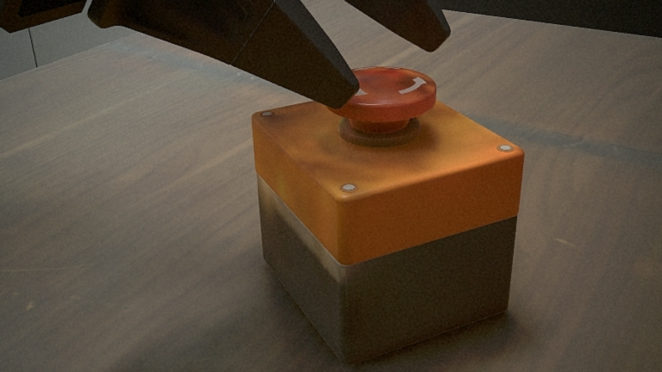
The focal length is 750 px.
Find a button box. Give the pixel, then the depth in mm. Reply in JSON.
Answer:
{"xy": [358, 192], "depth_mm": 223}

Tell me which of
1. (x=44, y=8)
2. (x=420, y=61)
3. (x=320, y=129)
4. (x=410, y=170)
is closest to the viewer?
(x=44, y=8)

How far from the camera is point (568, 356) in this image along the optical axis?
0.253 meters

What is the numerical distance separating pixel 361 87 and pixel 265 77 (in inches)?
1.41

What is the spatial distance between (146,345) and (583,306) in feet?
0.519

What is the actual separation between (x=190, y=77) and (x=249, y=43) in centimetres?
30.3

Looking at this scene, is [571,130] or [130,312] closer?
[130,312]

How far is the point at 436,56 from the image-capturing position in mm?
539

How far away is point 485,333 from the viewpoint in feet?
0.869

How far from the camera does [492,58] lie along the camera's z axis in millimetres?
530

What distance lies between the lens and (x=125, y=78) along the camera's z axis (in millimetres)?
515

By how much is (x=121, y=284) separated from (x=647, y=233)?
219 mm

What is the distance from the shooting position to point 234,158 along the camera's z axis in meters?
0.397

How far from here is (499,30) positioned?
0.591m

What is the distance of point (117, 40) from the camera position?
23.46 inches

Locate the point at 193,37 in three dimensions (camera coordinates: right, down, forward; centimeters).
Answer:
(-4.2, -4.5, 22.8)

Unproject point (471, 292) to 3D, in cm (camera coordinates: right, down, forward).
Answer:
(4.9, 3.7, 26.1)

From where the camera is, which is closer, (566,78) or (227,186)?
(227,186)
